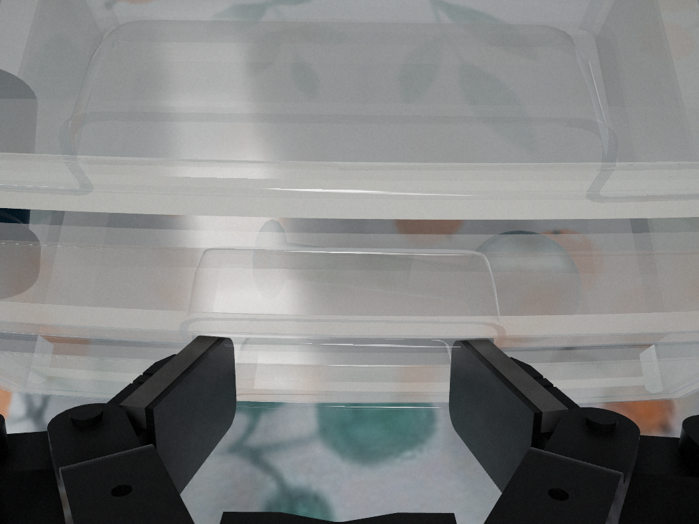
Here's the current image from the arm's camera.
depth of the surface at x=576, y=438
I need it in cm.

Roughly 10.2 cm.

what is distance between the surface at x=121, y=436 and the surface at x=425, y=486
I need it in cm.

Roughly 12.2 cm.

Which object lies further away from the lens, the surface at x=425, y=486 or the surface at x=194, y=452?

The surface at x=425, y=486.

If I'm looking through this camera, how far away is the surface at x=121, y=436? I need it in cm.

Roughly 10.2 cm.

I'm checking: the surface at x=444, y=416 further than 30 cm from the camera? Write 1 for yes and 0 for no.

0

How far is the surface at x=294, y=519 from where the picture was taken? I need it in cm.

Roughly 8.6 cm.

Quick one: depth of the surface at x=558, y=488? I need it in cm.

Roughly 8.1 cm.

